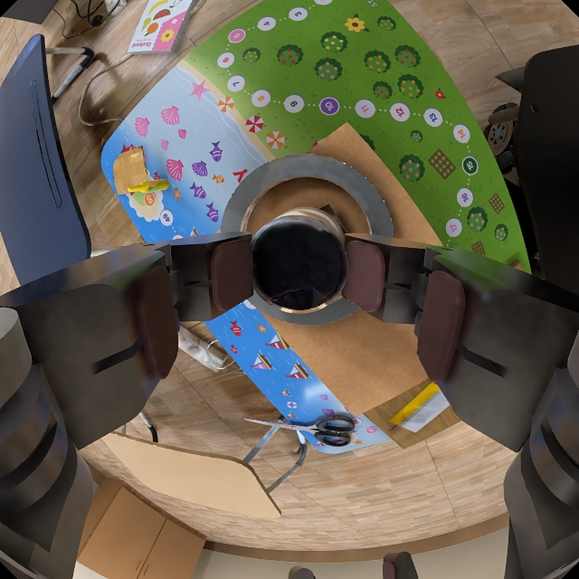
- How far is the light wooden folding desk at (x=215, y=476) from me, looking through this camera?
- Approx. 604 mm
- Range to the point at (x=93, y=200)?
- Approx. 638 mm
- Please give distance of the light wooden folding desk at (x=215, y=476) from the point at (x=454, y=72).
- Approx. 1128 mm
- Work out how far the point at (x=454, y=72) is from the camera's viewpoint.
- Approx. 370 mm
- Estimate depth: the point at (x=80, y=122).
- Approx. 544 mm
